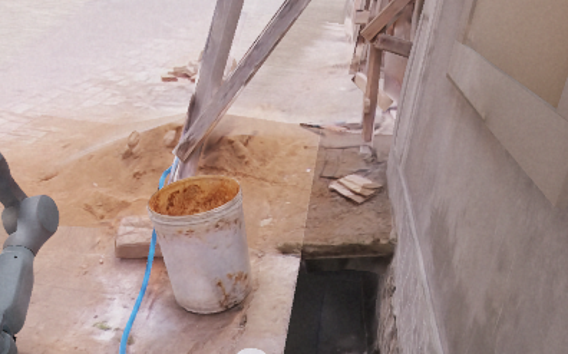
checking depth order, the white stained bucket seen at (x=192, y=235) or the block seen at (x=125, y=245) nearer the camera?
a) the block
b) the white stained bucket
b) the white stained bucket
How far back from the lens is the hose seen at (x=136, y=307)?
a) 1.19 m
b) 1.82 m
b) 1.82 m
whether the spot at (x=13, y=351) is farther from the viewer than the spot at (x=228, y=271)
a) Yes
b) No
b) No
